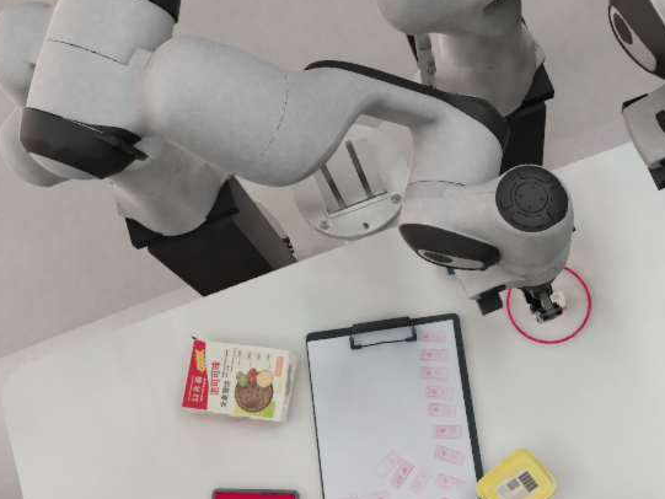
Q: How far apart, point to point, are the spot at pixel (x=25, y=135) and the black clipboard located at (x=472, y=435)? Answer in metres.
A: They're about 0.78 metres apart.
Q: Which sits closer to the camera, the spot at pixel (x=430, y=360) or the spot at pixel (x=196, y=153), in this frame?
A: The spot at pixel (x=196, y=153).
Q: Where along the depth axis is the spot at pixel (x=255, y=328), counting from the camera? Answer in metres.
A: Looks like 1.55 metres.
